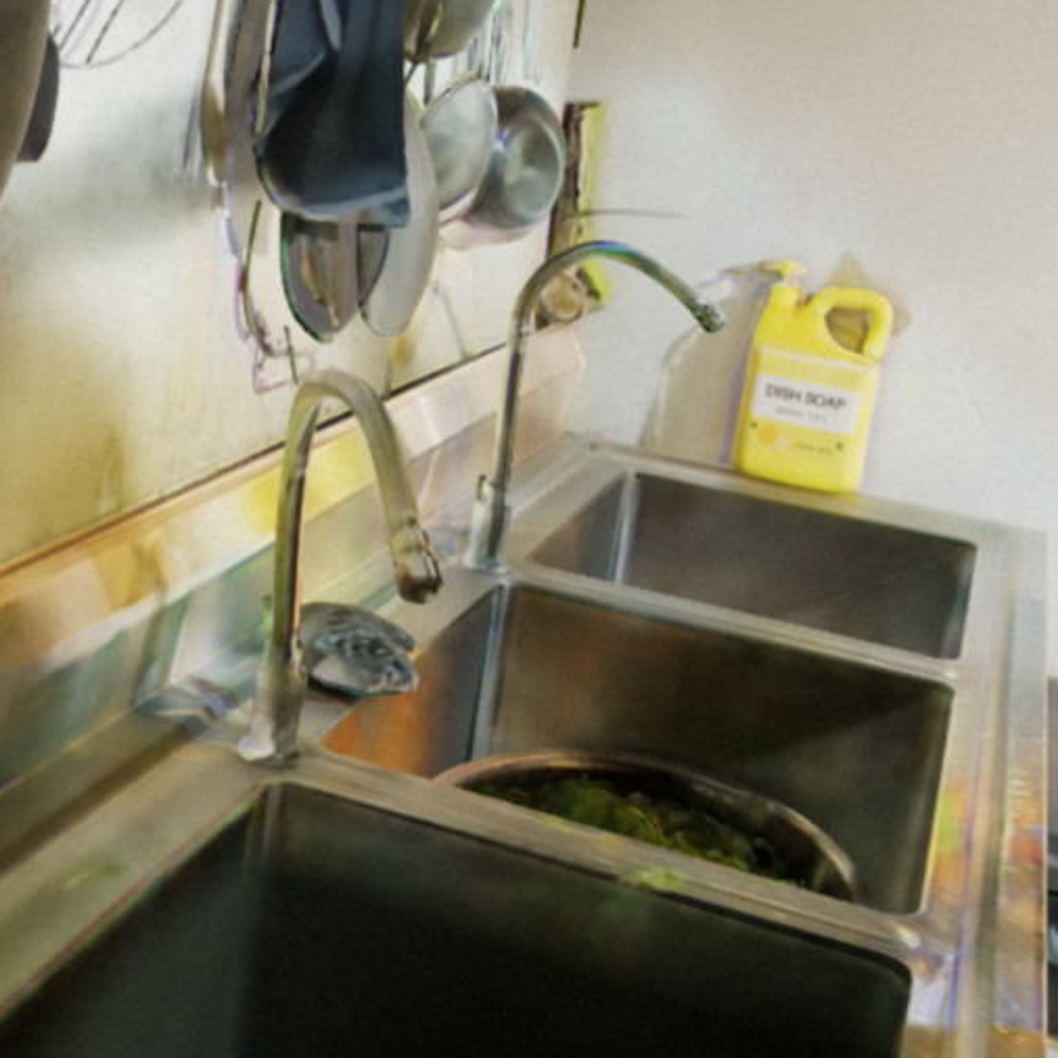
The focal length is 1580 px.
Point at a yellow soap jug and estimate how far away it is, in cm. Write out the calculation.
Location: (801, 394)
Endpoints: (788, 482), (827, 288)
Span in the image = √((827 - 788)² + (482 - 288)²) = 198 px
Actual span ≈ 22.7 cm
Depth = focal length × actual span / span in the image = 1580 × 22.7 / 198 = 181.1 cm
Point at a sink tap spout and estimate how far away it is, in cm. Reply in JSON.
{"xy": [427, 576], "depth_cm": 77.2}
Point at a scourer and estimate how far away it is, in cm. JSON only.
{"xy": [348, 634], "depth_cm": 114.5}
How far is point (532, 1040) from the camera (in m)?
0.973
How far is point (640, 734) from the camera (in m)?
1.387
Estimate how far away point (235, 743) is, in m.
1.037
